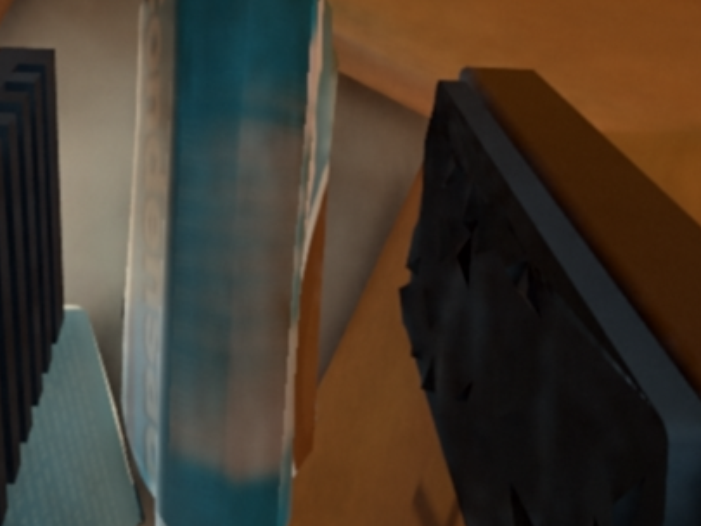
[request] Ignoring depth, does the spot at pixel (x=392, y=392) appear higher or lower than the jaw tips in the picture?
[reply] In the picture, the spot at pixel (x=392, y=392) appears lower than the jaw tips.
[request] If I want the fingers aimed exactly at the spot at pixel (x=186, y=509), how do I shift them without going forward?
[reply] It needs 6 mm to the left and 49 mm down.
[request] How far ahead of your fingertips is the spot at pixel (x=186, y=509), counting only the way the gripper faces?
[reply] 17 mm.
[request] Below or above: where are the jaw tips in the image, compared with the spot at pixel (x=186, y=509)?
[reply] In the image, the jaw tips are above the spot at pixel (x=186, y=509).
